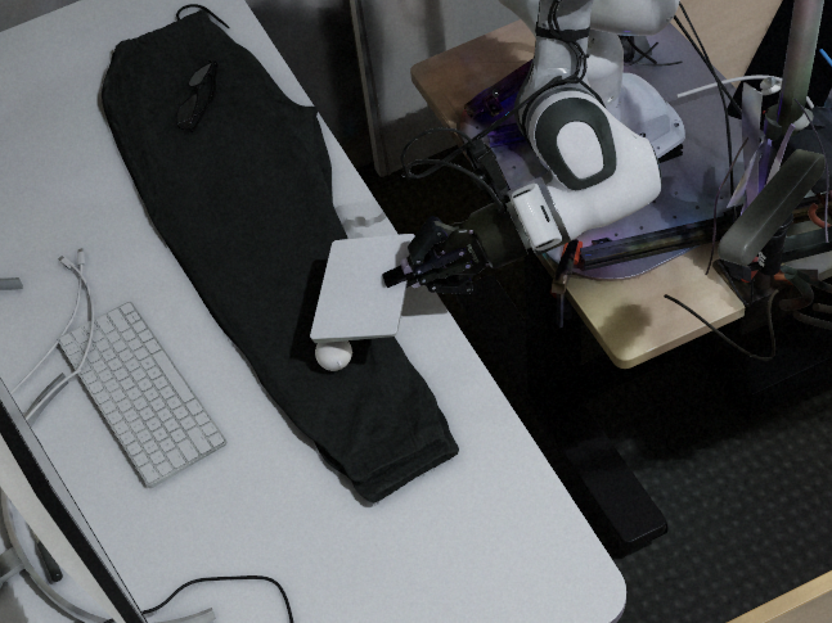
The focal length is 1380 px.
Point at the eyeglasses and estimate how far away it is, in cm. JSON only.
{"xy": [189, 108], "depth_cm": 209.4}
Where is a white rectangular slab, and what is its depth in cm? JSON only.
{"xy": [342, 296], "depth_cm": 175.2}
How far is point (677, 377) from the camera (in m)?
2.750
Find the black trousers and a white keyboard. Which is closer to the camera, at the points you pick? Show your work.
Black trousers: at (230, 186), depth ~ 199.9 cm
White keyboard: at (149, 427), depth ~ 177.0 cm
Comparison: 177.0 < 199.9
Answer: white keyboard
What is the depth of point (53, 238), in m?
2.020
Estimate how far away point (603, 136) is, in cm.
161.6
